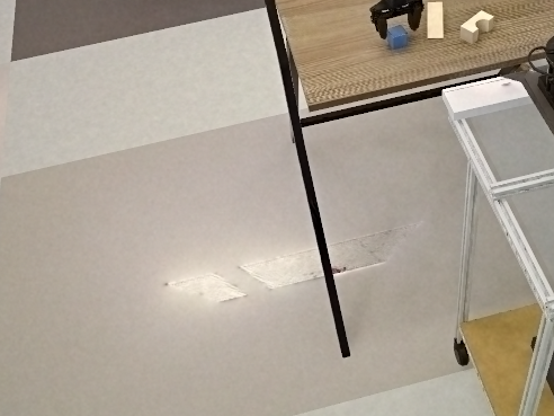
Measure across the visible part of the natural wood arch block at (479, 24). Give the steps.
Actual size ≈ 6.9 cm
Edge pixels: (461, 39), (491, 15)
Apparent size = √((491 - 461)² + (39 - 15)²) = 38 px
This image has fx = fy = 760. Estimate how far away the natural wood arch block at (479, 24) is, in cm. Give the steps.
Depth = focal length × actual size / apparent size = 760 × 6.9 / 38 = 138.0 cm
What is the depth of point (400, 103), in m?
2.18
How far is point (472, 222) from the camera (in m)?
1.38
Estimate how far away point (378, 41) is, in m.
1.42
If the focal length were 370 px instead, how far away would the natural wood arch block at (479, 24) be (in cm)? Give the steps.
Depth = focal length × actual size / apparent size = 370 × 6.9 / 38 = 67.2 cm
